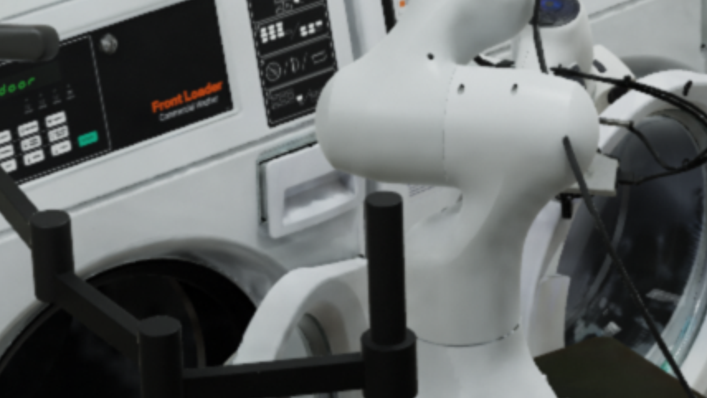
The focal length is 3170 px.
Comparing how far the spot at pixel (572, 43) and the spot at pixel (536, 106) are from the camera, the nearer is the spot at pixel (536, 106).
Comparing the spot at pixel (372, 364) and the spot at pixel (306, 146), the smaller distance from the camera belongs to the spot at pixel (372, 364).
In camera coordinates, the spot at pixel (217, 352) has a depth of 3.7 meters.
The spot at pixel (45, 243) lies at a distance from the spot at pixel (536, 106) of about 0.5 meters.
